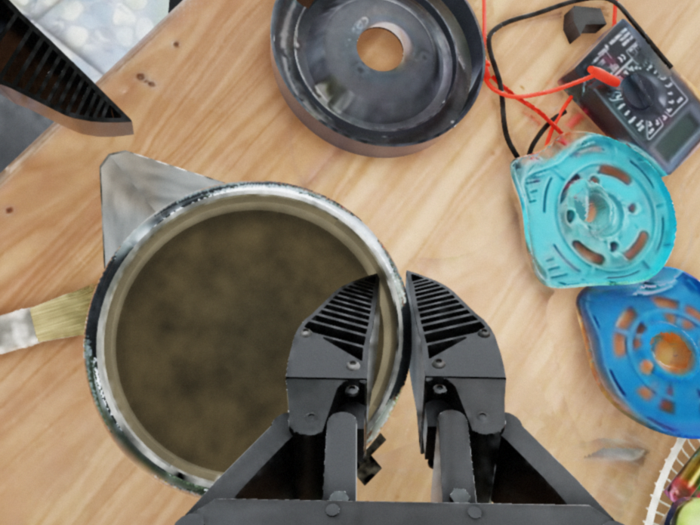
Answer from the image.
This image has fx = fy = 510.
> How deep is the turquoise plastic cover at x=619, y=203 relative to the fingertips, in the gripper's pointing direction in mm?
202 mm
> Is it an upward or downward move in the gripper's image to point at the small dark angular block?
up
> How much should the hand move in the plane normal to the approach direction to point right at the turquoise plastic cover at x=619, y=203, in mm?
178 mm right, 34 mm down
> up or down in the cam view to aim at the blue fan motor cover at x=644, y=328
down
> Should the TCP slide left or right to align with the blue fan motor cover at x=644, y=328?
right
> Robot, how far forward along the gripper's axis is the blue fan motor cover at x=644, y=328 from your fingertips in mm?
145 mm
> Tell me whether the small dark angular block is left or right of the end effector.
right
